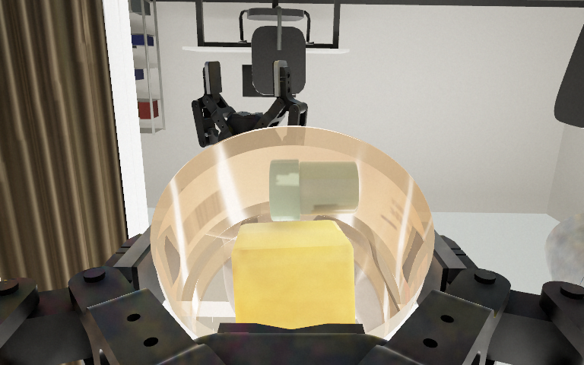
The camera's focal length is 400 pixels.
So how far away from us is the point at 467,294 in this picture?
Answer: 9.4 centimetres
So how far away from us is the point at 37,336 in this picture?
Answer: 9.4 centimetres
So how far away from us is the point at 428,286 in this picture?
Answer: 12.0 centimetres
